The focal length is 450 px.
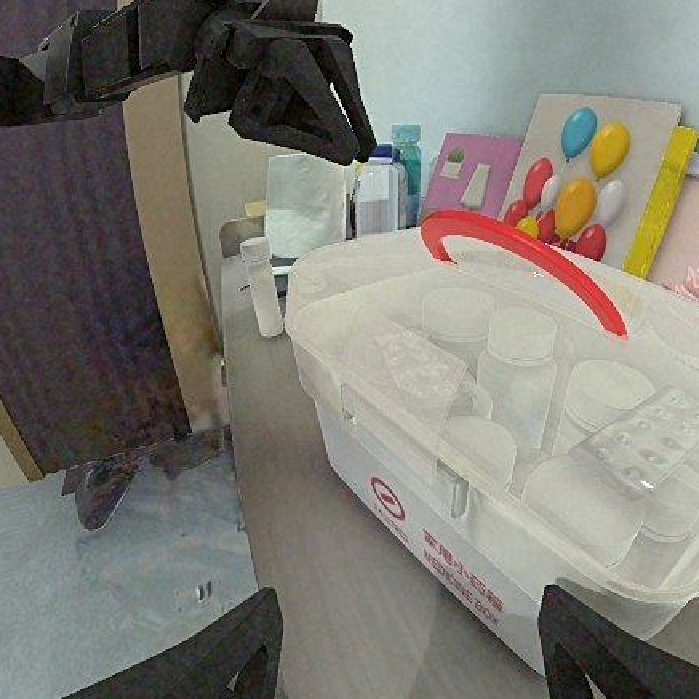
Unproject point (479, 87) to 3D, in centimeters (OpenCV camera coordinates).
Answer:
(16.4, -38.4, 55.4)

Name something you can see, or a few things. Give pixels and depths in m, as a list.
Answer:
- white plastic box (640, 496): 0.073 m

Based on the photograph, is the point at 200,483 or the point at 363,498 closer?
the point at 363,498

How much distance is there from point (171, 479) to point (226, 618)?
1.79 meters

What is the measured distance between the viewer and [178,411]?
1.83 m

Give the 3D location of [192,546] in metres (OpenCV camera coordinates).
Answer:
(-0.555, 0.635, 1.359)

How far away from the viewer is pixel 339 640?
6.41 inches

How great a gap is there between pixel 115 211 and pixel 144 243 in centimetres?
16.3

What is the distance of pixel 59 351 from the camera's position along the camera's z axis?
154.8 cm

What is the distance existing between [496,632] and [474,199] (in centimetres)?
52.7

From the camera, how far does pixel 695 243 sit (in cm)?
26.7

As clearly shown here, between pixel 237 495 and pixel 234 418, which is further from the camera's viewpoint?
pixel 237 495

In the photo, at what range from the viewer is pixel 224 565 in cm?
128.3

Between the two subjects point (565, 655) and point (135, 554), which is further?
point (135, 554)

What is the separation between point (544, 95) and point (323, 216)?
1.046ft

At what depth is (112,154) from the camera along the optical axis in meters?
1.32

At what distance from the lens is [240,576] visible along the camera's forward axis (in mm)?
1241

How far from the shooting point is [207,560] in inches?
51.31
